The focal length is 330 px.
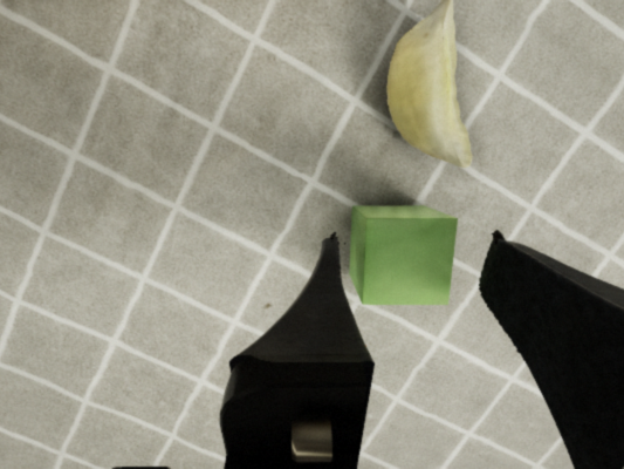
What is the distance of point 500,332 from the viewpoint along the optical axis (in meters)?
0.167

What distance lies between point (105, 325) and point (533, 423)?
9.08 inches

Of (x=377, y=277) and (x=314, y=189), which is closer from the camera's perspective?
(x=377, y=277)

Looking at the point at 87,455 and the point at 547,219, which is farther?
the point at 87,455

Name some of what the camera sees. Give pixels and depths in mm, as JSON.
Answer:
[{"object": "pale yellow green dumpling", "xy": [422, 95], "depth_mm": 118}, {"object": "green cube block", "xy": [399, 257], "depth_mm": 121}]

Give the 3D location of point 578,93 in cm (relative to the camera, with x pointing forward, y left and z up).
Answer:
(14.1, -11.4, 6.0)

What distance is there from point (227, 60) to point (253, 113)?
23 millimetres

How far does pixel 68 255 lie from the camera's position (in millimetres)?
149

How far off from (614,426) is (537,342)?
26 mm

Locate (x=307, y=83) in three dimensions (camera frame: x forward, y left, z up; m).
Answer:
(0.134, 0.002, 0.062)

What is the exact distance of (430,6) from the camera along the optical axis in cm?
13.0

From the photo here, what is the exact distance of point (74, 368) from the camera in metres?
0.164

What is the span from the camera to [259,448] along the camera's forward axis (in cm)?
5.5

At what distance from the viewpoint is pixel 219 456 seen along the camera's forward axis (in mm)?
178

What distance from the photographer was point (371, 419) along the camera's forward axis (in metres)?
0.175

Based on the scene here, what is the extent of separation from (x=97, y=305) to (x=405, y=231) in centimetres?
14.6

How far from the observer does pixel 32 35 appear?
0.424ft

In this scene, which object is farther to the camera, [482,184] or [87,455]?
[87,455]
